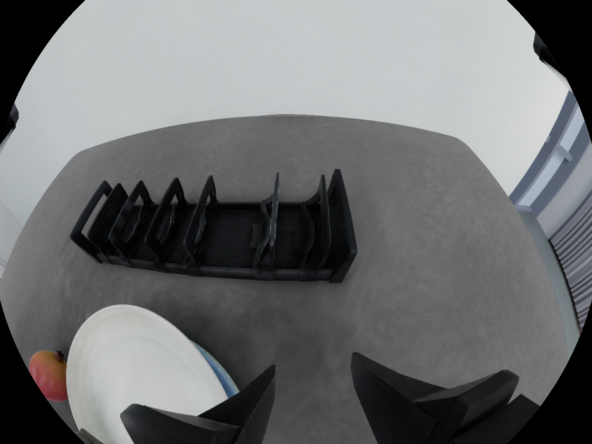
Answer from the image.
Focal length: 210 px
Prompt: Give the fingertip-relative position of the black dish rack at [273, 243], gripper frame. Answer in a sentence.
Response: It needs 3cm left, 7cm up and 9cm forward.

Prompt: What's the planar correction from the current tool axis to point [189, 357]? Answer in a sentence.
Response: The gripper should go 10cm left and 3cm down.

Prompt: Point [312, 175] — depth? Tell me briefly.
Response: Around 37cm.

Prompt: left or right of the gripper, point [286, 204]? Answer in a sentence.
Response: It's left for point [286, 204].

